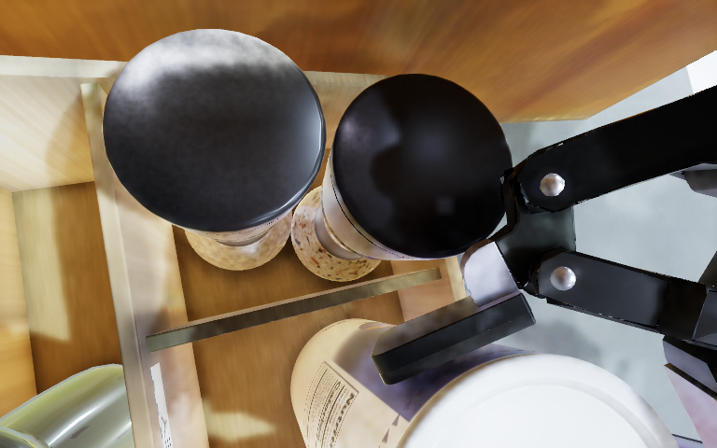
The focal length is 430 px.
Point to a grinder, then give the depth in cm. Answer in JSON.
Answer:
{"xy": [238, 162], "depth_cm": 11.5}

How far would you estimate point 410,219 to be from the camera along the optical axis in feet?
0.406

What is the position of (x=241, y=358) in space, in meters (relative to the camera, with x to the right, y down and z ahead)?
(-0.067, 0.077, 0.244)

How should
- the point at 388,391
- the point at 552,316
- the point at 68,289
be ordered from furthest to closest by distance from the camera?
the point at 552,316
the point at 68,289
the point at 388,391

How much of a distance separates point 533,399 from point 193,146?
10.2 centimetres

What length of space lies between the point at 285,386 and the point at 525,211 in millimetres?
198

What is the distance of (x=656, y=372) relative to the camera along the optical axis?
1.043 ft

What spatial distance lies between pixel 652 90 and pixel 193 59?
0.391 metres

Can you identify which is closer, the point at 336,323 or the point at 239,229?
the point at 239,229

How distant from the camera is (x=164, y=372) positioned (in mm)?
165

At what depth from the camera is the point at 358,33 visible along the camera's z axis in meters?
0.180

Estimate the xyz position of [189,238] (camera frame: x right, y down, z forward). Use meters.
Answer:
(-0.092, 0.008, 0.233)

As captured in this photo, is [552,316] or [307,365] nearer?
[307,365]

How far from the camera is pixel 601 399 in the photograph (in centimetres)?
9.5

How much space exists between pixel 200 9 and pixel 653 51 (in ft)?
0.772

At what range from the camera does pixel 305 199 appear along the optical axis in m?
0.250

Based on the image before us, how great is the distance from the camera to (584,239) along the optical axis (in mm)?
323

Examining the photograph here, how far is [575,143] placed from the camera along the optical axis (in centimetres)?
8.6
